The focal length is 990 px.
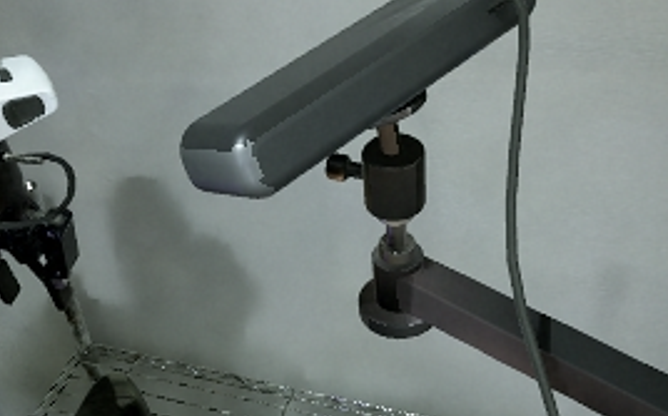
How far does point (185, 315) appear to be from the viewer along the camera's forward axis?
53.47 inches

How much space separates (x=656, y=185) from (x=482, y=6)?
0.660 m

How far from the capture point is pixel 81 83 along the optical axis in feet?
3.742

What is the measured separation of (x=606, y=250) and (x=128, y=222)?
588mm

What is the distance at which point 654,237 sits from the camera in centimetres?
105.6

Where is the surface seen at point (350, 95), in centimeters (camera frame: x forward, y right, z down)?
(36.6, 0.6, -4.1)

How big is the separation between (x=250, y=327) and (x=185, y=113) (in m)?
0.347

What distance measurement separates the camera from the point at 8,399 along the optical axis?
1.640 metres

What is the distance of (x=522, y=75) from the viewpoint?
39.9 centimetres

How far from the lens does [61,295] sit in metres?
0.831

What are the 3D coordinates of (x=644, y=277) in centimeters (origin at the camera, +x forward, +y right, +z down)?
(109.3, 33.1, 7.6)

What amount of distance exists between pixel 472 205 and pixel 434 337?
0.223 metres

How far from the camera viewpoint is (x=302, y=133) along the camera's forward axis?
1.156 feet

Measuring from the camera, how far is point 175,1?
1.032 meters
